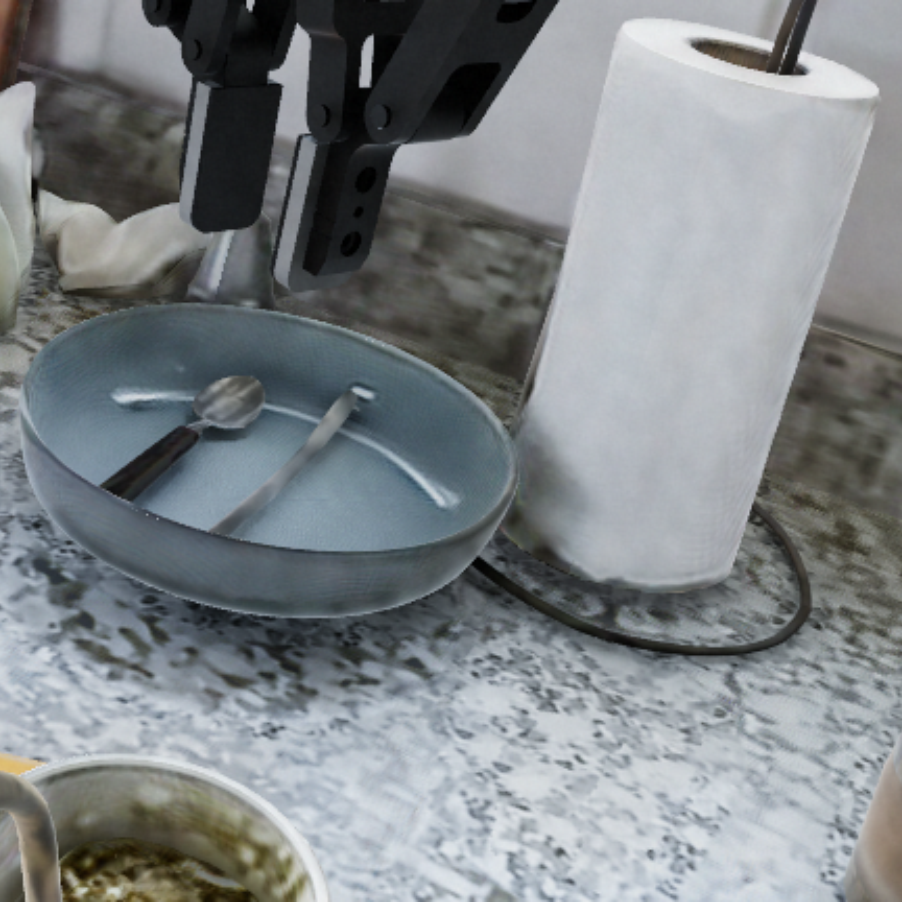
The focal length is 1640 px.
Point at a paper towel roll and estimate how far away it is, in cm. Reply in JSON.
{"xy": [679, 289], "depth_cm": 56.1}
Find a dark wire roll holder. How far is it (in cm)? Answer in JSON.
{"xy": [781, 533], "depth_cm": 68.0}
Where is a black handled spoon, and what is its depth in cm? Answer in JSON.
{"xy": [136, 477], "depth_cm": 59.5}
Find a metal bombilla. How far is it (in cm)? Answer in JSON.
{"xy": [46, 880], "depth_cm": 27.5}
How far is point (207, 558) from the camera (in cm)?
52.4
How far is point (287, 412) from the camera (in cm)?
67.9
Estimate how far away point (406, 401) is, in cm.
66.7
